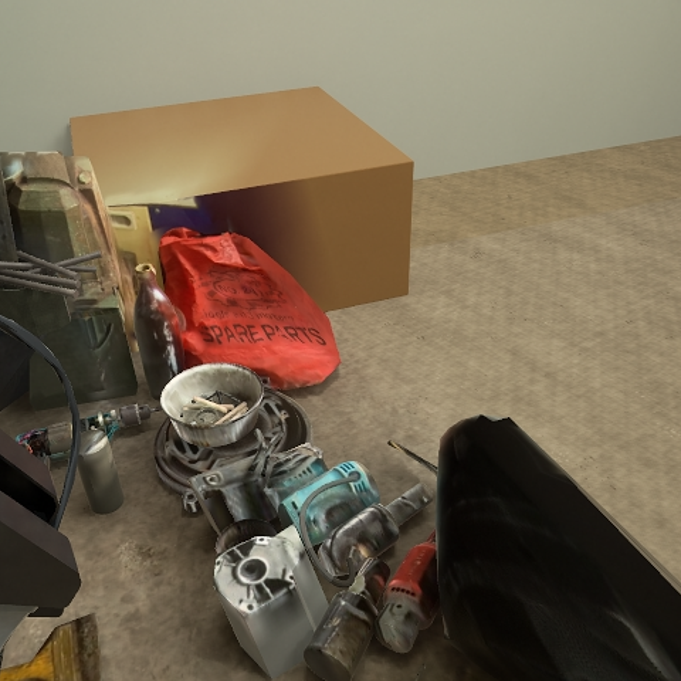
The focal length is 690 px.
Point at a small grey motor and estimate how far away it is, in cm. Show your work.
Pixel: (335, 632)
Edges: (327, 608), (374, 630)
Size in the image = √((374 - 327)² + (630 - 608)²) = 52 px
Real size ≈ 6.0 cm
Distance = focal length · real size / size in the image = 690 · 6.0 / 52 = 79.6 cm
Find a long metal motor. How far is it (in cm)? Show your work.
Pixel: (365, 536)
Edges: (364, 509), (390, 547)
Size in the image = √((390 - 364)² + (547 - 509)²) = 46 px
Real size ≈ 6.0 cm
Distance = focal length · real size / size in the image = 690 · 6.0 / 46 = 90.0 cm
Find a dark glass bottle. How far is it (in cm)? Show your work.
Pixel: (159, 332)
Edges: (134, 335), (180, 326)
Size in the image = √((180 - 134)² + (335 - 326)²) = 47 px
Real size ≈ 7.7 cm
Distance = focal length · real size / size in the image = 690 · 7.7 / 47 = 113.0 cm
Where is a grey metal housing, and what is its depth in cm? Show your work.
Pixel: (253, 575)
Edges: (247, 540), (300, 662)
Size in the image = √((300 - 247)² + (662 - 540)²) = 133 px
Real size ≈ 15.5 cm
Distance = focal length · real size / size in the image = 690 · 15.5 / 133 = 80.4 cm
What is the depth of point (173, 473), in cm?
105.9
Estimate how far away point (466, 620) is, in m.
0.75
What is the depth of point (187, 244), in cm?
125.2
